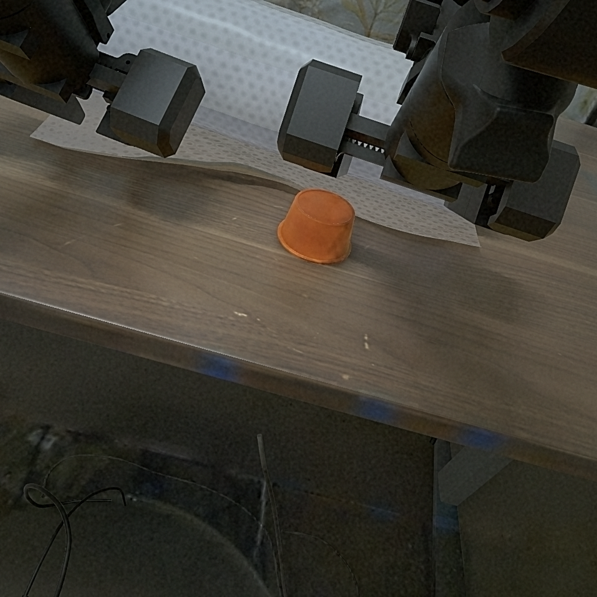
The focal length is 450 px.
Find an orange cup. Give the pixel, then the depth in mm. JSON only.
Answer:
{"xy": [315, 219], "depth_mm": 333}

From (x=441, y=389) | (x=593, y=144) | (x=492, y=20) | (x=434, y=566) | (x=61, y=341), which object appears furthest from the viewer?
(x=61, y=341)

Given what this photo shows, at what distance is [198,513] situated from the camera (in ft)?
3.374

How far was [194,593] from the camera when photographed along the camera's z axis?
36.21 inches

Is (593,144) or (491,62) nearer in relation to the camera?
(491,62)

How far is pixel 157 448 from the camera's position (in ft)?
3.647

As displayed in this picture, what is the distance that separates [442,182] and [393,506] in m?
1.085

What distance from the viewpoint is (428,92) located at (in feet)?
0.629

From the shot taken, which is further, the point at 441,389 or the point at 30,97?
the point at 30,97

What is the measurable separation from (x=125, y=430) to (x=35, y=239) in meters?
0.940

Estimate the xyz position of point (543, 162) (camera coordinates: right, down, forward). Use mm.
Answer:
(91, -50, 168)

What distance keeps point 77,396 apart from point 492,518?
1032 millimetres

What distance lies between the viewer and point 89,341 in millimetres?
279

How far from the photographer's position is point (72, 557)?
0.914 metres

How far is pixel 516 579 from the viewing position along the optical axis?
2.852 ft

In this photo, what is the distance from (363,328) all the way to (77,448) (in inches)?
39.37

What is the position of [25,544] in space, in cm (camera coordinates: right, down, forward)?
(-54.8, 49.5, 91.0)

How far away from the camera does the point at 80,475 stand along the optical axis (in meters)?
1.026
